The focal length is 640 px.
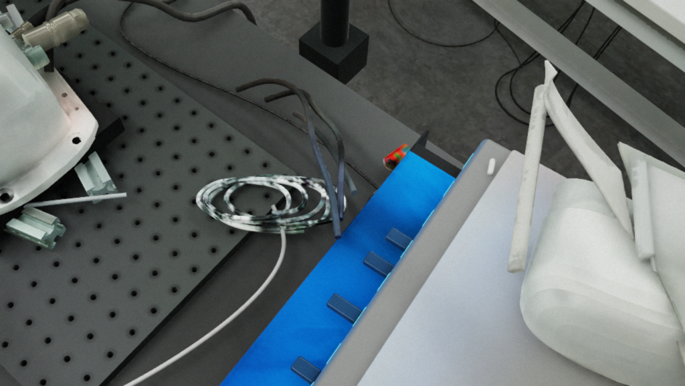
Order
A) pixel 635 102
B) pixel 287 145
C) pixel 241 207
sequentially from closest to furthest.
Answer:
pixel 241 207, pixel 287 145, pixel 635 102

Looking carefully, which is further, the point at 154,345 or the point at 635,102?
the point at 635,102

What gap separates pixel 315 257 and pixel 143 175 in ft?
0.630

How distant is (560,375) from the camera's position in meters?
0.438

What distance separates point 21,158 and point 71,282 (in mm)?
119

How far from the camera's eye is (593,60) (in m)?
1.495

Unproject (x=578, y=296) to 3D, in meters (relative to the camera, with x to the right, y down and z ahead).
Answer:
(0.141, 0.061, 0.379)

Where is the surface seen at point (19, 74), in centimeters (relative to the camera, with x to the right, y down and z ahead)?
(-27.9, -10.3, 55.1)

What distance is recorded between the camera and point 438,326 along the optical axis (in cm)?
45.2

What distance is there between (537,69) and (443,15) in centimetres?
31.2

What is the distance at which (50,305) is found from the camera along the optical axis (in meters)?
0.569

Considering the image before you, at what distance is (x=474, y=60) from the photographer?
5.754ft

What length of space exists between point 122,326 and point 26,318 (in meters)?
0.085

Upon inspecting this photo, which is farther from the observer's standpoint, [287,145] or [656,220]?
[287,145]

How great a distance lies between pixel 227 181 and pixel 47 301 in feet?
0.632

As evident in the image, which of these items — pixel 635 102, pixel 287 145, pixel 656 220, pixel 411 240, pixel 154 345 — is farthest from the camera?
pixel 635 102

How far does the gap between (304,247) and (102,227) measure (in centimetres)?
19.3

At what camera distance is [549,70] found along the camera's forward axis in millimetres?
418

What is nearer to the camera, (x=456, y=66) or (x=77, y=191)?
(x=77, y=191)

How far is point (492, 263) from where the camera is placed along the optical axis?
0.477 m

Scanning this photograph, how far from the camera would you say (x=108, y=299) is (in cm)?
57.3

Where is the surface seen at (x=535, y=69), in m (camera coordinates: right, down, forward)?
(0.529, -0.338, 1.747)

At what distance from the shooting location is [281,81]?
613 mm
